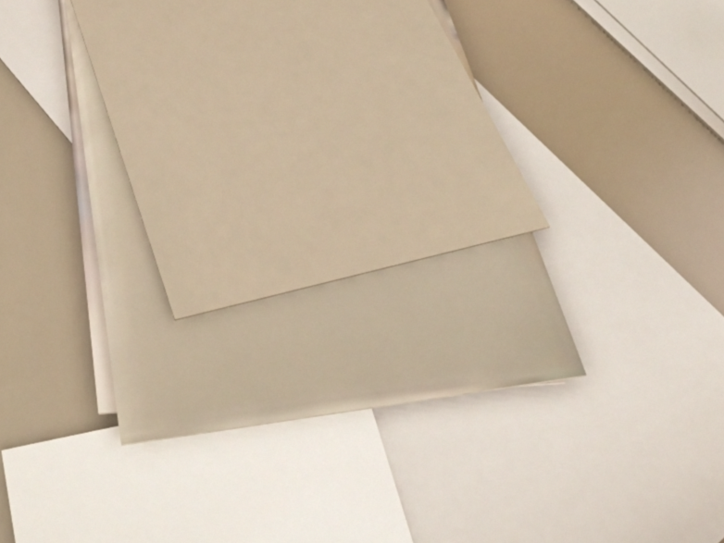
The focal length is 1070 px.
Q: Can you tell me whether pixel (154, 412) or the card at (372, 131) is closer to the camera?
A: Pixel (154, 412) is in front.
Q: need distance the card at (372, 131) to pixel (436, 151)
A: Just about 2.1 cm.
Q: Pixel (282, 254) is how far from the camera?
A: 30.7 cm.
